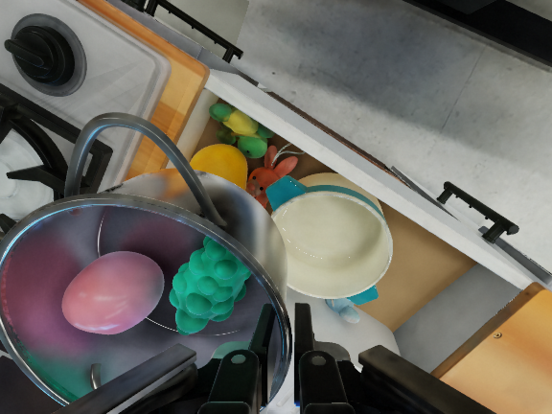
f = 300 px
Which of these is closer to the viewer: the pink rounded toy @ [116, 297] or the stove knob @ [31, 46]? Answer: The pink rounded toy.
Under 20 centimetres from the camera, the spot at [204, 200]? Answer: Yes.
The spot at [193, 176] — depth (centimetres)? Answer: 10.7 centimetres.
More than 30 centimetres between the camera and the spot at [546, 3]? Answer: Yes.
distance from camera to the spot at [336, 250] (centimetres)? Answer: 35.5 centimetres.
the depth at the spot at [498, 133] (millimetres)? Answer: 740 millimetres.
